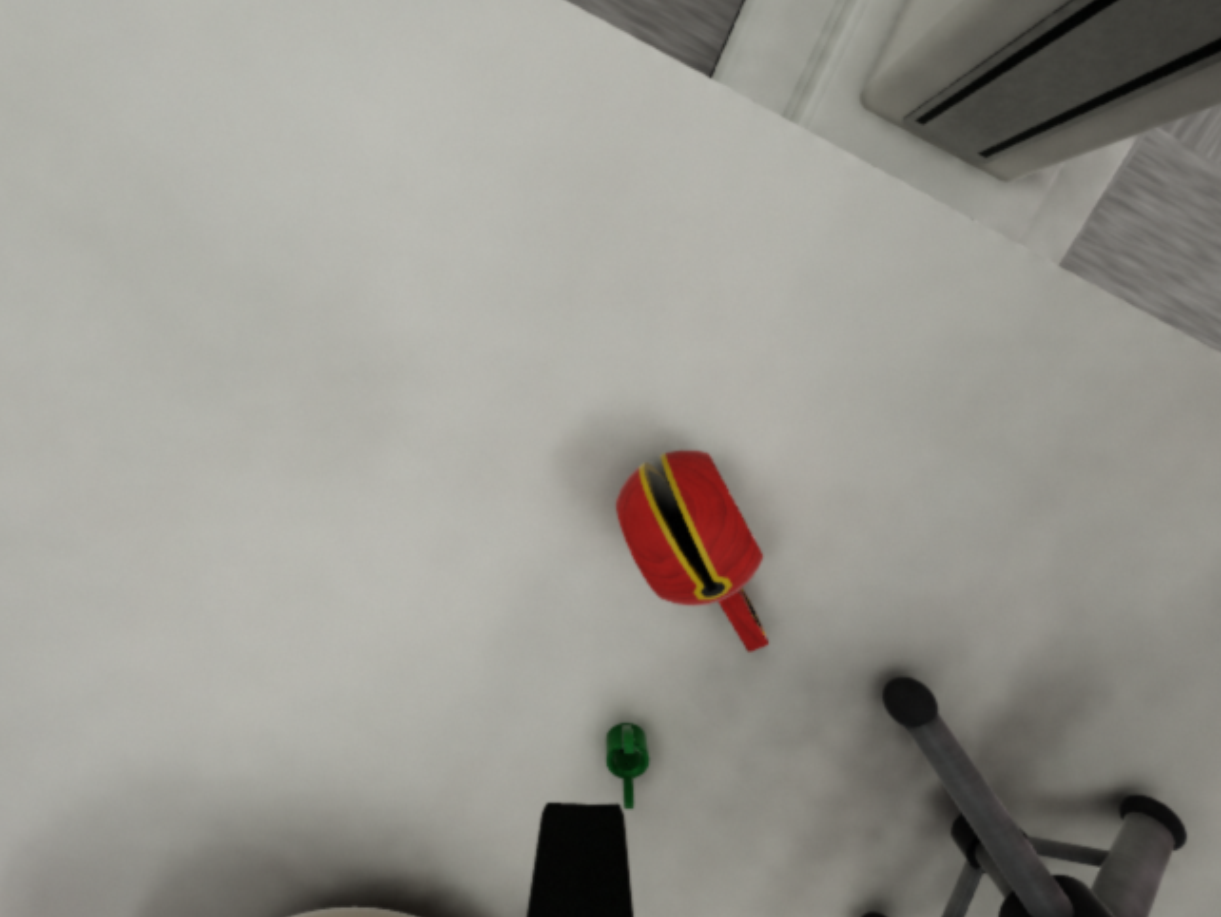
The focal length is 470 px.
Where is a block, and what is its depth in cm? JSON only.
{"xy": [678, 543], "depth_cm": 13.7}
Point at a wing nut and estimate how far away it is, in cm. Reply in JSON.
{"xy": [620, 767], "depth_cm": 19.8}
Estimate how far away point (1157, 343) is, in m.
0.171
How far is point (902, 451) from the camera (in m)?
0.180
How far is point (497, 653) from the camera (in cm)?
19.8
